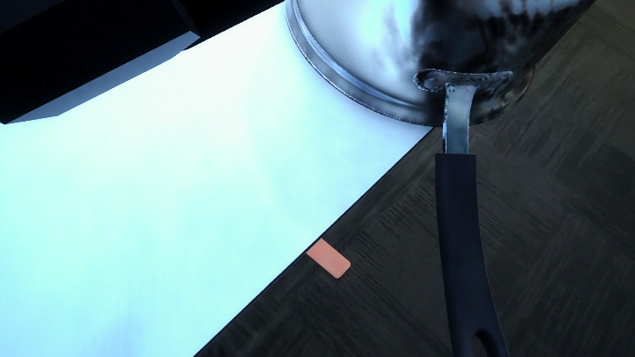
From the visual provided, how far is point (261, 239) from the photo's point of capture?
0.691 ft

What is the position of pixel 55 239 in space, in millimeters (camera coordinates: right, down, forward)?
(-112, 26, 190)

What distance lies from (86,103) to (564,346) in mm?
957

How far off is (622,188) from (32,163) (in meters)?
1.246

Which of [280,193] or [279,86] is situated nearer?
[280,193]

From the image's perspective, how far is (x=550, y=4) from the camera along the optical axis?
20.2cm

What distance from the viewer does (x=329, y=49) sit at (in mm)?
258

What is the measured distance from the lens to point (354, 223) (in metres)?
0.919

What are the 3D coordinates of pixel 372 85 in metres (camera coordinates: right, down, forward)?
(0.030, -0.052, 0.256)

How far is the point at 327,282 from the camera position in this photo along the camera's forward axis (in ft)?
2.790

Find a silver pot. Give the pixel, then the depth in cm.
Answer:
[427,20], 21.1 cm

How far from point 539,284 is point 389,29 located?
2.883 feet

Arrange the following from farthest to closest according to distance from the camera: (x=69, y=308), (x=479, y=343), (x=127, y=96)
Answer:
(x=479, y=343)
(x=127, y=96)
(x=69, y=308)

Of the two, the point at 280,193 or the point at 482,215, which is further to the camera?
the point at 482,215

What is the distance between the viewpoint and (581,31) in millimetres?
1370

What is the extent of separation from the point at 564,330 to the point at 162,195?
3.066 feet

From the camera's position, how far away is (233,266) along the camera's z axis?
7.94 inches

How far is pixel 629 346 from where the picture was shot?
36.28 inches
